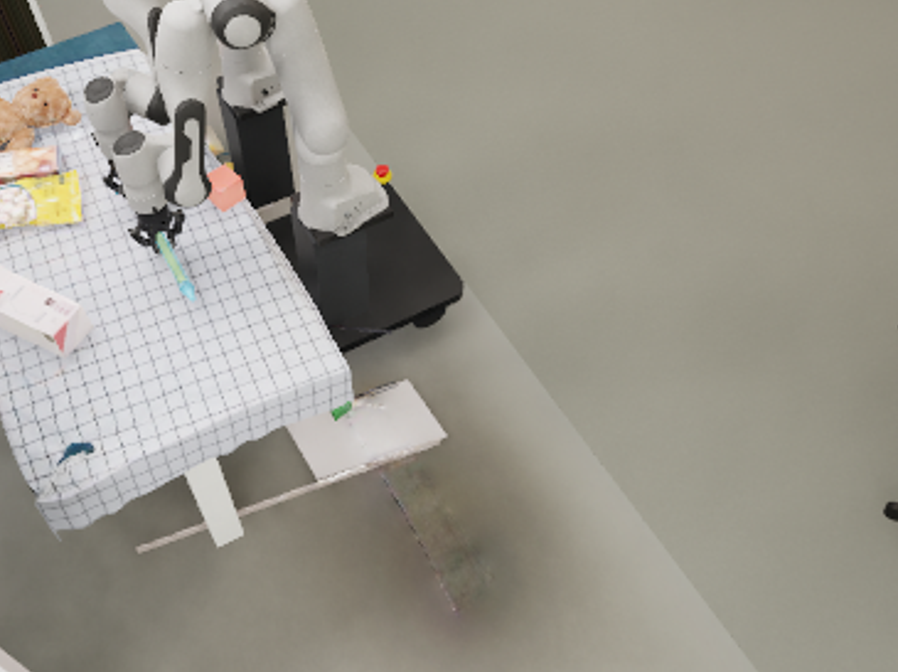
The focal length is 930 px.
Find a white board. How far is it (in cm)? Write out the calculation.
Position in the image: (404, 429)
Opposite edges: (300, 450), (427, 408)
Size in pixels = √((427 − 300)² + (450 − 408)²) = 134 px
True size ≈ 39.8 cm
Depth = focal length × true size ÷ size in pixels = 930 × 39.8 ÷ 134 = 276.2 cm
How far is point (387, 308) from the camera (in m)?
2.83
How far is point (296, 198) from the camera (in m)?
2.31
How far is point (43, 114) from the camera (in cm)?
242.2
